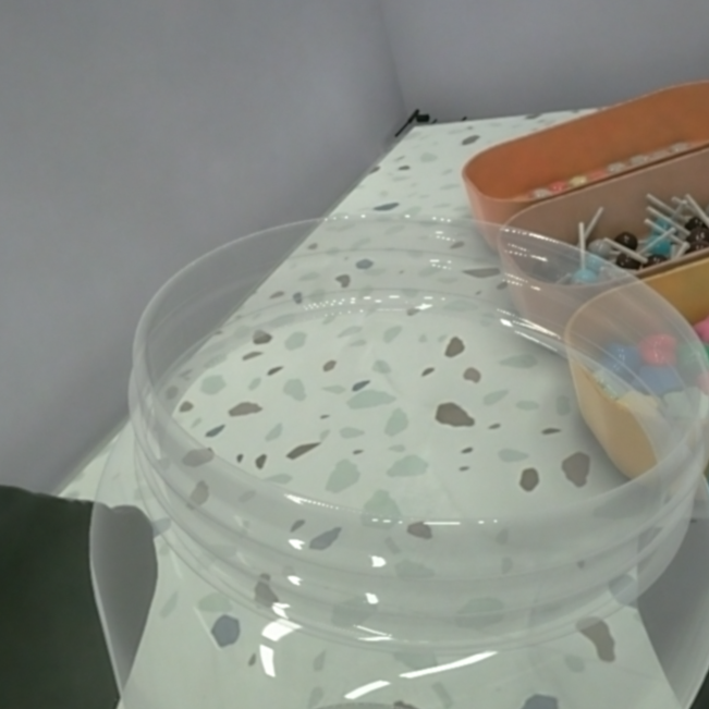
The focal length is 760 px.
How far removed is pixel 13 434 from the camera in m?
0.423

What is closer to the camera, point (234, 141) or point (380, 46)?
point (234, 141)

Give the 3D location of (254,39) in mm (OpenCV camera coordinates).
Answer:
(-77, -241, 585)

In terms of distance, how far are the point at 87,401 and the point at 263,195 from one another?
0.227 m

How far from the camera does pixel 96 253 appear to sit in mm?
467

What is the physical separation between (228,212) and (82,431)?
20.1 centimetres

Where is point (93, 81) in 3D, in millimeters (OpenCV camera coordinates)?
(-158, -165, 460)

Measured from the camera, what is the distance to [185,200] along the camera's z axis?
20.88 inches

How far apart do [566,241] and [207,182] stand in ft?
0.847

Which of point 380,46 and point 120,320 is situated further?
point 380,46

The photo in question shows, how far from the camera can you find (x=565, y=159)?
0.536 metres

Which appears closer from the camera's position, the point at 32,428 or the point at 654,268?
the point at 654,268

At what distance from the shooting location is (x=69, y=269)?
45.1 centimetres

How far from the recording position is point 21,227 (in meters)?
0.422

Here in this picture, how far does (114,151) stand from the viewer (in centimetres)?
47.6

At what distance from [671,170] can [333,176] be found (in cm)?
32.5

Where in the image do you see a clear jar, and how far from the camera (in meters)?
[370, 537], 0.054 meters

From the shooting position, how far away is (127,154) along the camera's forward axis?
485 millimetres
